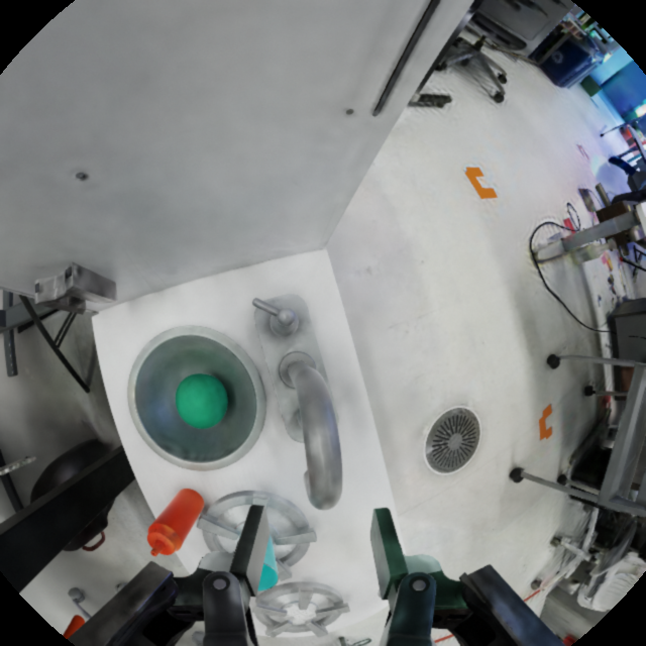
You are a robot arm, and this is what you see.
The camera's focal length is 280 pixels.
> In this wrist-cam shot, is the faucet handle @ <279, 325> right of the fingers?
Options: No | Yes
No
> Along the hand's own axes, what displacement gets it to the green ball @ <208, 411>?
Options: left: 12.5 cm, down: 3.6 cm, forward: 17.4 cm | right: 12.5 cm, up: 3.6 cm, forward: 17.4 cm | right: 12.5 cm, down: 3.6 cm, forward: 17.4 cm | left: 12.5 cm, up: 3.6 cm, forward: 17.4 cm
left: 12.5 cm, down: 3.6 cm, forward: 17.4 cm
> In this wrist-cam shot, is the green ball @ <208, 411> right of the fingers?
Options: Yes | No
No
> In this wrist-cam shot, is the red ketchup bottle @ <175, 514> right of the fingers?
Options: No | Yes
No
